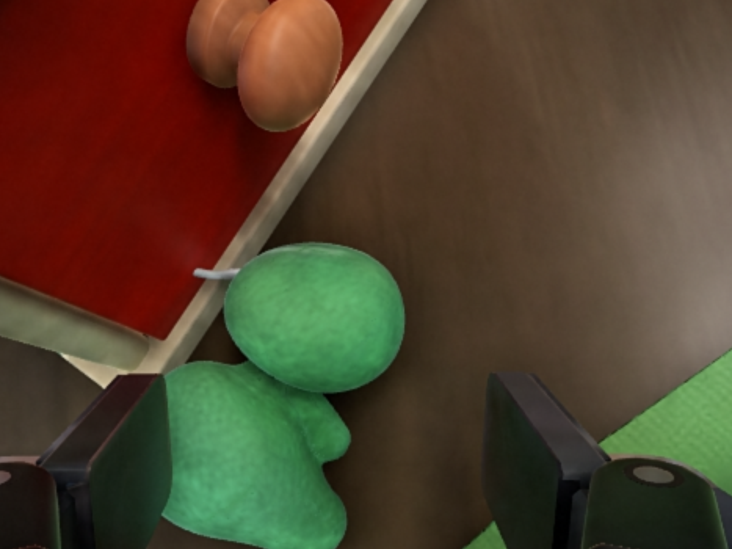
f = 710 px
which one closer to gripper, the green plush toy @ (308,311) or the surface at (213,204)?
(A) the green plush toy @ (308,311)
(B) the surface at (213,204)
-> A
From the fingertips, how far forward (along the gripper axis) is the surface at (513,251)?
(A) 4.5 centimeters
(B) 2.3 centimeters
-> A
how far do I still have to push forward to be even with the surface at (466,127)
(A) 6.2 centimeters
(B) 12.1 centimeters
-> A
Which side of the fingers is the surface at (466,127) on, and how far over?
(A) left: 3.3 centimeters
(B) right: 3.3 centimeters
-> B
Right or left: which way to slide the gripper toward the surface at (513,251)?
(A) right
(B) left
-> A
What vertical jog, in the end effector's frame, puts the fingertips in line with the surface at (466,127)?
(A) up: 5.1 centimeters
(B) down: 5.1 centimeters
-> A
